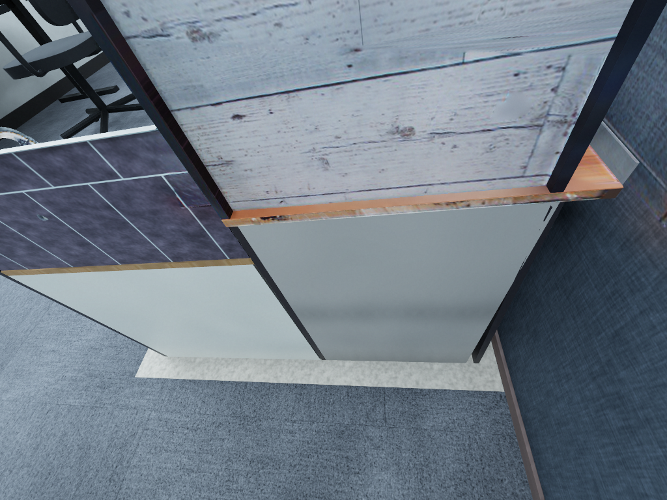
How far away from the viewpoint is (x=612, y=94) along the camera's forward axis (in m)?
0.197

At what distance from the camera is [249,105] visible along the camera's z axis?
235 mm

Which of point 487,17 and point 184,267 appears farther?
point 184,267

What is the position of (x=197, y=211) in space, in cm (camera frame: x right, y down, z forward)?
(-15.6, -4.5, 32.8)

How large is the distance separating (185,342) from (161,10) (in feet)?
2.284

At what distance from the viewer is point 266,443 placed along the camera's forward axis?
2.133 feet

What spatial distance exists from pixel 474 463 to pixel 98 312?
2.700ft

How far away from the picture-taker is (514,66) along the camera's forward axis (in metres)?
0.198

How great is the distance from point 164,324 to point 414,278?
545 mm

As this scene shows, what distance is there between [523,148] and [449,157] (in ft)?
0.196

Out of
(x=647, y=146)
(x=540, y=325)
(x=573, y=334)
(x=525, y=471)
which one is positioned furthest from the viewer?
(x=525, y=471)

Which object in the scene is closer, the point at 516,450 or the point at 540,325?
the point at 540,325

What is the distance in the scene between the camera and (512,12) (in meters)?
0.176

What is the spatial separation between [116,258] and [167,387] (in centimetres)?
51.8

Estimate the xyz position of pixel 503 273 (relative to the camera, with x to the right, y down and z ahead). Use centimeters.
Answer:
(22.3, 3.1, 37.5)

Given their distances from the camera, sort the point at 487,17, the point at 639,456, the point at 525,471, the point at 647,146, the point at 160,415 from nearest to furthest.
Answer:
1. the point at 487,17
2. the point at 647,146
3. the point at 639,456
4. the point at 525,471
5. the point at 160,415

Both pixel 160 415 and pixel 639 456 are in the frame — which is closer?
pixel 639 456

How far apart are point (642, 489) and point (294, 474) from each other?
0.557m

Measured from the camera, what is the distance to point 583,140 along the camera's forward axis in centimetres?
22.4

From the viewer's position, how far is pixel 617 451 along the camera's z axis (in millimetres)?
319

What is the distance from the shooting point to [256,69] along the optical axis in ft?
0.700

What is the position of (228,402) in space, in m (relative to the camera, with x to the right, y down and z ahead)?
(-0.264, 0.384, 0.721)

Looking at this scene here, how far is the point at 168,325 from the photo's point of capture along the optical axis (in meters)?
0.623
